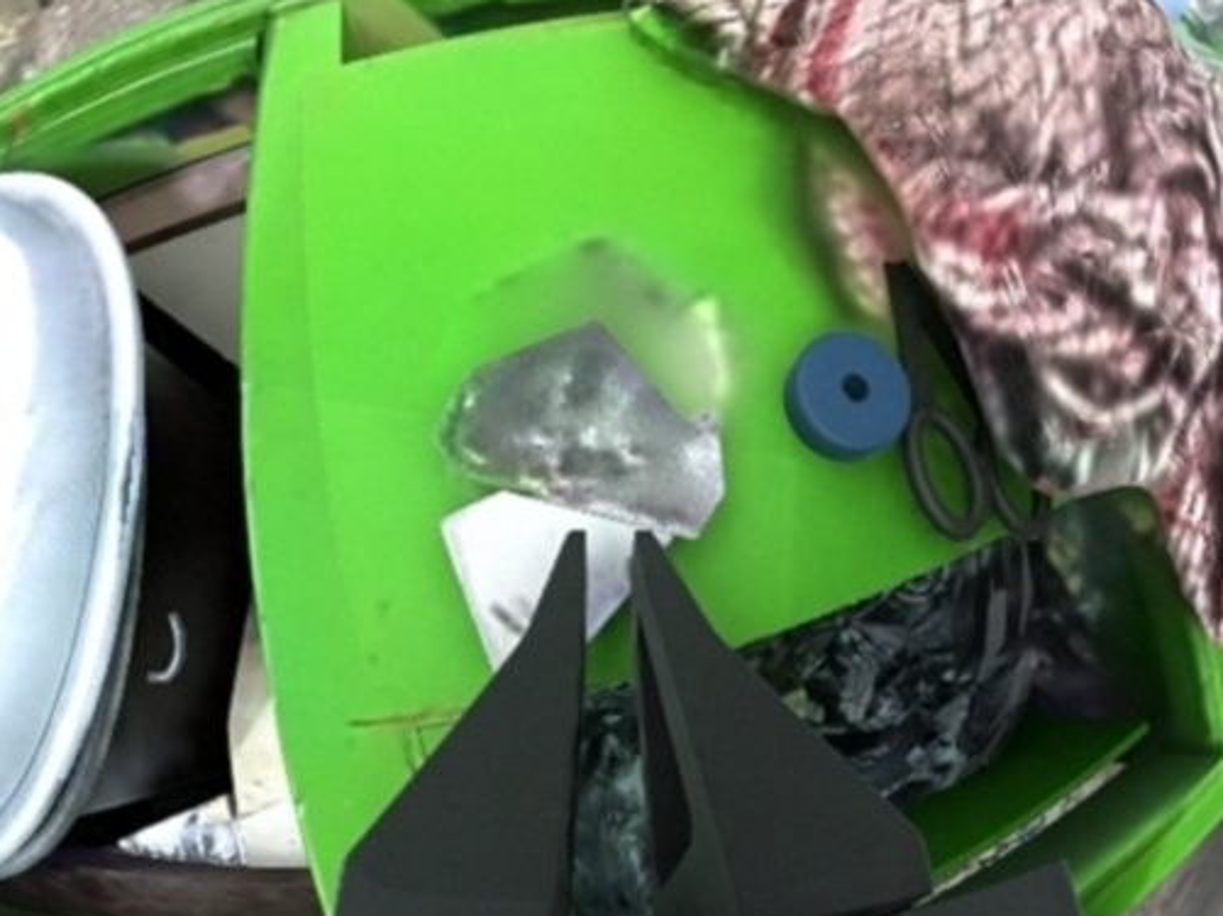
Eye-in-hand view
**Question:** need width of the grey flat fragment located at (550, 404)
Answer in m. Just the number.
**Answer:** 0.043

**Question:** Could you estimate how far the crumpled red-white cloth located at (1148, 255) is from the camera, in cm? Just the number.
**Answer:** 10.8

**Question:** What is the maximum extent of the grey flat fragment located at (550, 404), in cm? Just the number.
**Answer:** 6.2

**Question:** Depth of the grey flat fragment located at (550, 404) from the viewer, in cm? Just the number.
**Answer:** 14.7

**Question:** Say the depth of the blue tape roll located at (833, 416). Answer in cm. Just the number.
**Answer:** 14.0

